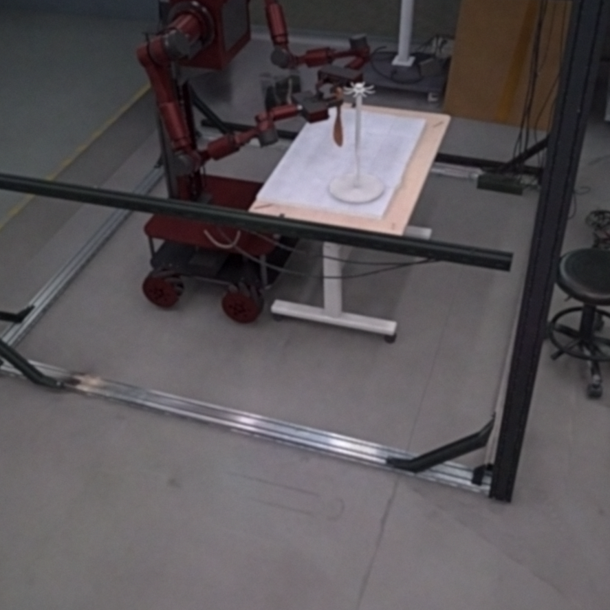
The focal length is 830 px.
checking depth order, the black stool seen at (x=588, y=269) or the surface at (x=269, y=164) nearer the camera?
The black stool seen at (x=588, y=269).
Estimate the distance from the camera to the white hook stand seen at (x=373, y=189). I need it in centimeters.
319 cm.
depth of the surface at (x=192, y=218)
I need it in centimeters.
249 cm.
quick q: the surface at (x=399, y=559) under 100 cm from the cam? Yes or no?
No.
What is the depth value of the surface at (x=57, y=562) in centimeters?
271 cm.
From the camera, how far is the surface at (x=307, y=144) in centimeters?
350 cm.
